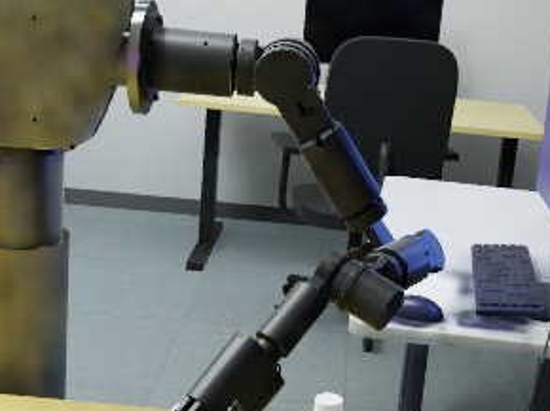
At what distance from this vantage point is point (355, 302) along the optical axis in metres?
1.237

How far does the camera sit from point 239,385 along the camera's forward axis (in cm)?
117.9

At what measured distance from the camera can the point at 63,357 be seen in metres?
1.671

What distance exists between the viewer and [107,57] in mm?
1482

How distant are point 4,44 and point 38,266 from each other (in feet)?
1.088

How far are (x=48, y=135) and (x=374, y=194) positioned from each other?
46.2 centimetres

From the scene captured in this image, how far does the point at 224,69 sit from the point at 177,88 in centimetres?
7.9

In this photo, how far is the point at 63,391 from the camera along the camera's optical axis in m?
1.691

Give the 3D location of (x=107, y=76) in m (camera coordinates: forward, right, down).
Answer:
(1.503, -0.234, -0.182)

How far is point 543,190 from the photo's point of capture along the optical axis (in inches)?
83.73

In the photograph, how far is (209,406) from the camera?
1.155m

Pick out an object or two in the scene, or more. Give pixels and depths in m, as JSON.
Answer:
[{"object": "keyboard", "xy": [497, 268], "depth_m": 2.149}]

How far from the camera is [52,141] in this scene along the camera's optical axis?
149.8 centimetres

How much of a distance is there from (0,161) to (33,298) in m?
0.209

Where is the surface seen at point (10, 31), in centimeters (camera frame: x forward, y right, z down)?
(145.1, -35.4, -23.5)
